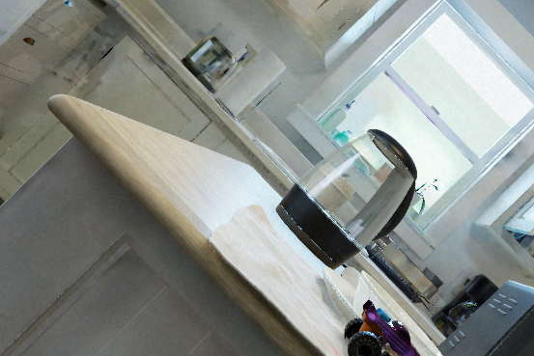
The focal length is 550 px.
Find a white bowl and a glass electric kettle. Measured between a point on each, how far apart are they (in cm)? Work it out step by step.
White bowl: at (404, 317), depth ≈ 67.1 cm
Glass electric kettle: at (371, 178), depth ≈ 83.1 cm
Difference in the image plane ≈ 18.0 cm
Depth difference = 83.1 − 67.1 = 16.0 cm
Distance = √(difference in the image plane² + depth difference²) = √(18.0² + 16.0²) = 24.1 cm
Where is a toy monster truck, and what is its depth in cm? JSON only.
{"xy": [370, 328], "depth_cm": 45.6}
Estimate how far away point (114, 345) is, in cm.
43.6
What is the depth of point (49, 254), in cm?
42.3
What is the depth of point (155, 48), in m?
2.011
